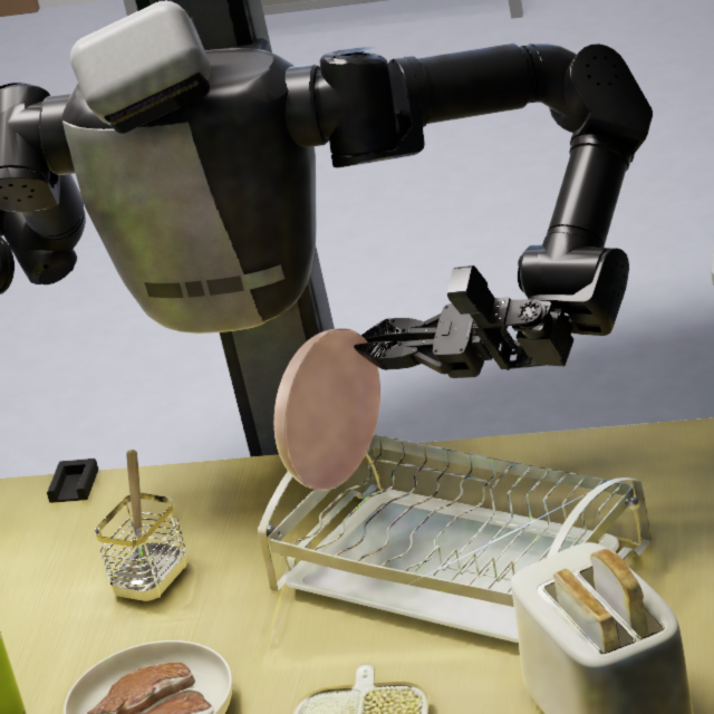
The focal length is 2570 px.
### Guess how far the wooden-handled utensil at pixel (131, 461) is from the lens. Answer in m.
3.38 meters

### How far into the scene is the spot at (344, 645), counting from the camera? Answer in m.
3.20 meters

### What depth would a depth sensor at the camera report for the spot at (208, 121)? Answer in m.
3.20 meters

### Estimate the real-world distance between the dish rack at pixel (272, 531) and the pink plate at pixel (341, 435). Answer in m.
0.16 meters

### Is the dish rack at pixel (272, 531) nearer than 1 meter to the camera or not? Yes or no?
no

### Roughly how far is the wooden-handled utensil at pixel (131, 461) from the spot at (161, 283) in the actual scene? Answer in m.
0.24 meters

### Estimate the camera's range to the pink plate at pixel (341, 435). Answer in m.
3.35 meters

